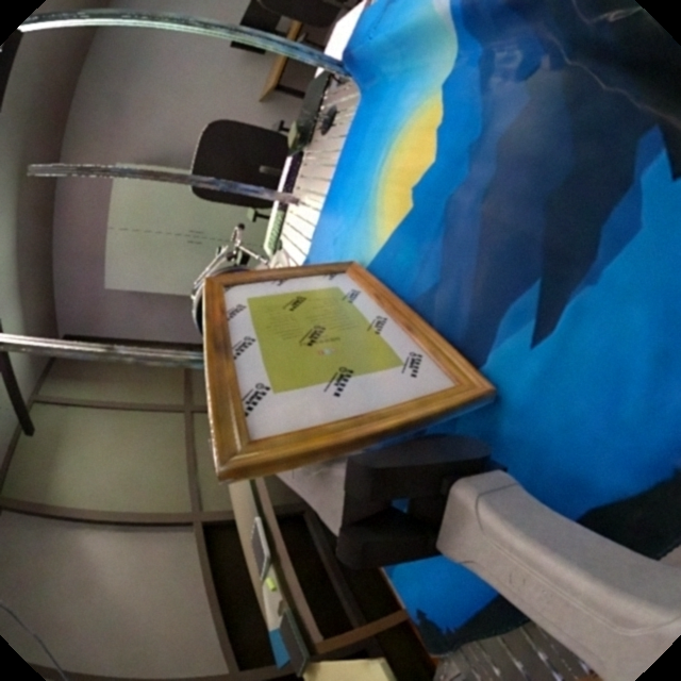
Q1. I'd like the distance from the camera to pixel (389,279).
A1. about 0.456 meters

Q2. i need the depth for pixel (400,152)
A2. about 0.440 meters

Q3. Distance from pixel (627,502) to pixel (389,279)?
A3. about 0.409 meters

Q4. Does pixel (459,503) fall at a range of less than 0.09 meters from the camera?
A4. nope

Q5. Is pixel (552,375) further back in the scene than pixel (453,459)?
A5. yep

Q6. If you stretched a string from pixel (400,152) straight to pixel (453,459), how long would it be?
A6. about 0.462 meters

